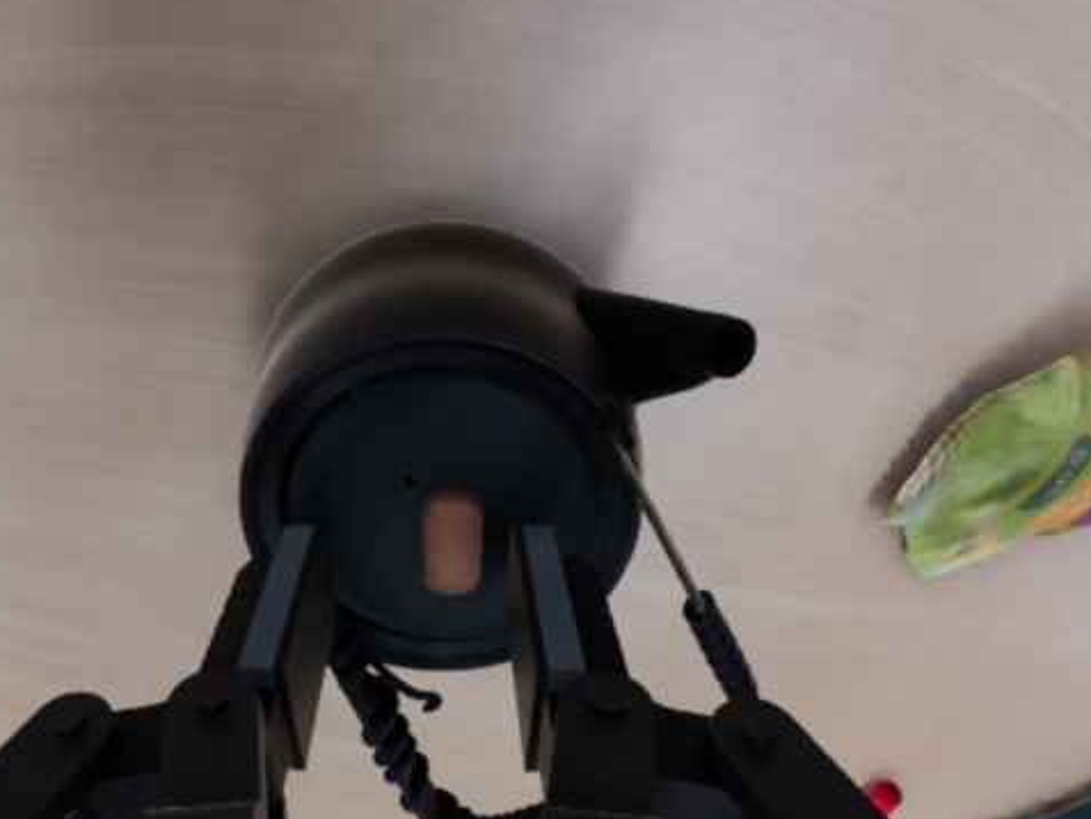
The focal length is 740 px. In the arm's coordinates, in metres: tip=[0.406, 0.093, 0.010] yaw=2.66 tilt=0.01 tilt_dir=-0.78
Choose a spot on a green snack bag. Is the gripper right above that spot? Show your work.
Green snack bag: at (1064, 431)
Where the gripper would land: (422, 546)
Offset right in the picture ≈ 0.189 m
Offset up in the picture ≈ 0.009 m
Picture right, in the arm's axes = (cos(yaw), sin(yaw)) = (cos(2.66), sin(2.66)) = (-0.886, 0.463)
Picture up, in the arm's axes = (-sin(yaw), cos(yaw)) = (-0.463, -0.886)
Move = offset right * picture right + offset up * picture up = 0.189 * (-0.886, 0.463) + 0.009 * (-0.463, -0.886) = (-0.172, 0.080) m
Goal = tip + move = (0.406, 0.093) + (-0.172, 0.080) = (0.234, 0.173) m
Length of the move = sqrt((-0.172)^2 + 0.080^2) = 0.190 m
Lined up (within 0.02 m)? 0.190 >= 0.02, so no
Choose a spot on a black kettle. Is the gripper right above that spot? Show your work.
Black kettle: at (371, 284)
Where the gripper would land: (422, 546)
Offset right in the picture ≈ -0.011 m
Offset up in the picture ≈ 0.042 m
Picture right, in the arm's axes = (cos(yaw), sin(yaw)) = (cos(2.66), sin(2.66)) = (-0.886, 0.463)
Picture up, in the arm's axes = (-sin(yaw), cos(yaw)) = (-0.463, -0.886)
Move = offset right * picture right + offset up * picture up = -0.011 * (-0.886, 0.463) + 0.042 * (-0.463, -0.886) = (-0.010, -0.042) m
Goal = tip + move = (0.406, 0.093) + (-0.010, -0.042) = (0.396, 0.051) m
Length of the move = sqrt((-0.010)^2 + (-0.042)^2) = 0.043 m
Lined up (within 0.02 m)? 0.043 >= 0.02, so no
